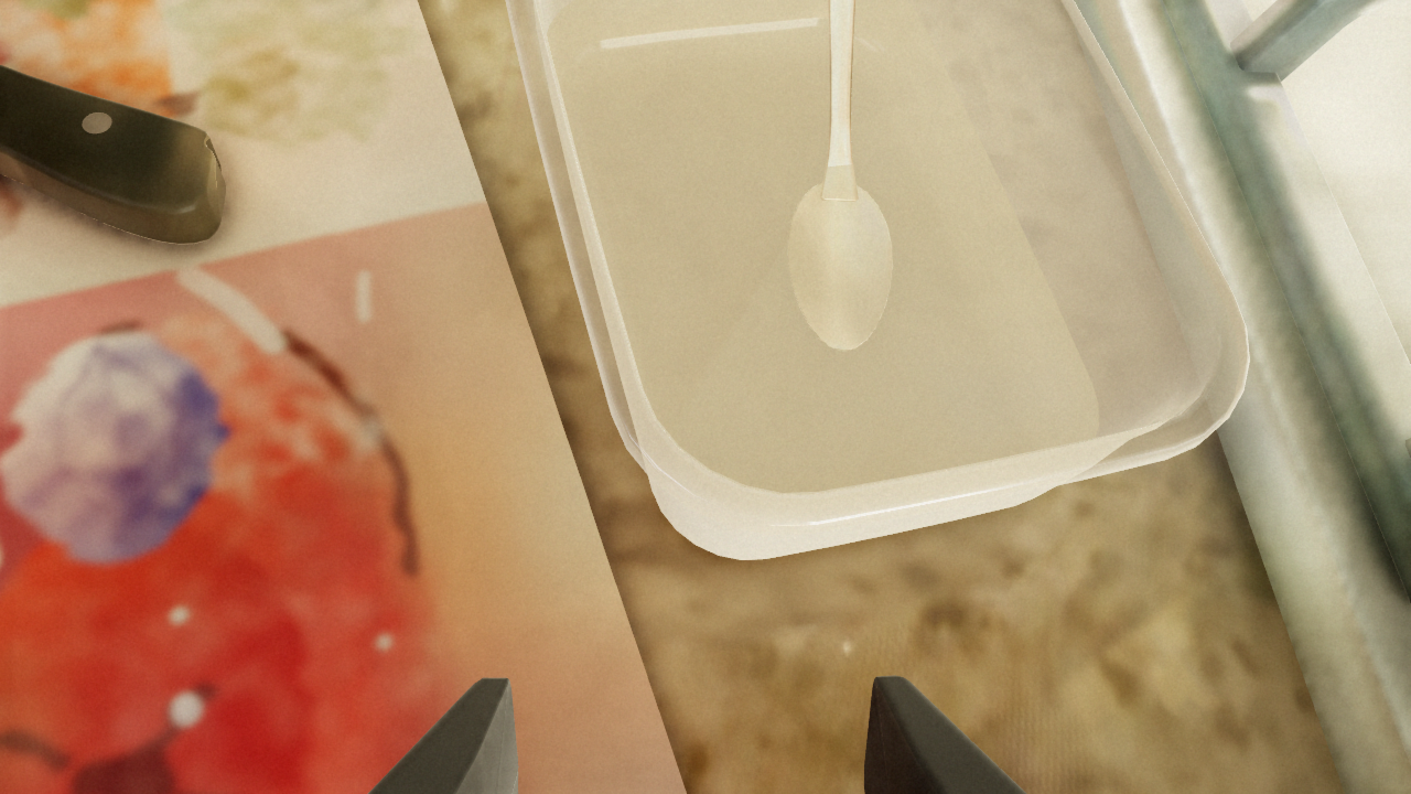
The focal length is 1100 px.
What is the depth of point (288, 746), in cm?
18.1
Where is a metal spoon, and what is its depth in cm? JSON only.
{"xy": [844, 40], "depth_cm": 22.9}
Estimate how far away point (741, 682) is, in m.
0.197
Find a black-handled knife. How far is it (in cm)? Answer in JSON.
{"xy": [75, 131], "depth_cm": 21.5}
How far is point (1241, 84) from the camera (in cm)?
25.4
